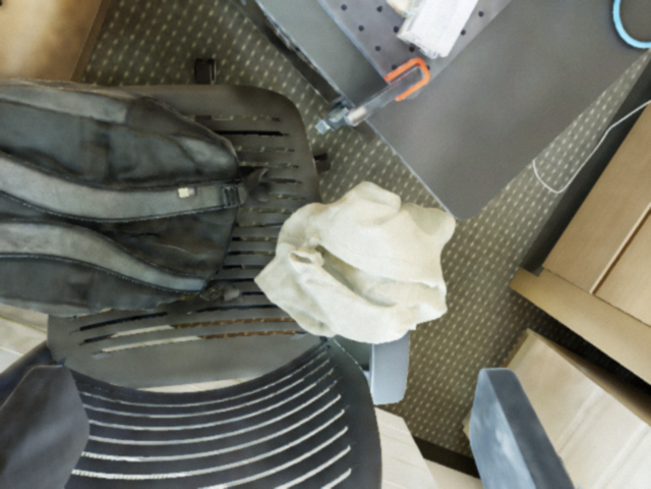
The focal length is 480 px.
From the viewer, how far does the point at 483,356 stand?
1494 millimetres

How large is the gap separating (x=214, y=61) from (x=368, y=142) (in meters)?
0.389

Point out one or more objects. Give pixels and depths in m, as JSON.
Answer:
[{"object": "black chair", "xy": [166, 370], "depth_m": 0.854}, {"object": "blue cable", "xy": [634, 42], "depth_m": 0.535}, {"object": "beige cloth", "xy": [388, 252], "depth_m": 0.578}]

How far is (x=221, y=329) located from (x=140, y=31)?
687 millimetres

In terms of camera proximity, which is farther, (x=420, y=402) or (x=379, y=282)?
(x=420, y=402)

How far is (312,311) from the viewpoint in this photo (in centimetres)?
69.5

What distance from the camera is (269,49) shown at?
3.654 feet

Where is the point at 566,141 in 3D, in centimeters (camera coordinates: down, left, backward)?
(-28.6, -66.7, -133.6)

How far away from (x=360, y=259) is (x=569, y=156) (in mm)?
1024

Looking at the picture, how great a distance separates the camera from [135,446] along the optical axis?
0.621m

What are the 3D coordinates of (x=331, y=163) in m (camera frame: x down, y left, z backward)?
(-0.204, -0.014, -1.217)

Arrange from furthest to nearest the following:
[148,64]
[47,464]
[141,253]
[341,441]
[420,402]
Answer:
[420,402]
[148,64]
[141,253]
[341,441]
[47,464]

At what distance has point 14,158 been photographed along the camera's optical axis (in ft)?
2.119

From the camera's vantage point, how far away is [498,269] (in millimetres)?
1416

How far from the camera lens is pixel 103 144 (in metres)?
0.671

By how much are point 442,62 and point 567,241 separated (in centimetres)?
95.6

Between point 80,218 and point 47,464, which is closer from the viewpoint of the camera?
point 47,464

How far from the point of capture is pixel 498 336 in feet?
4.864
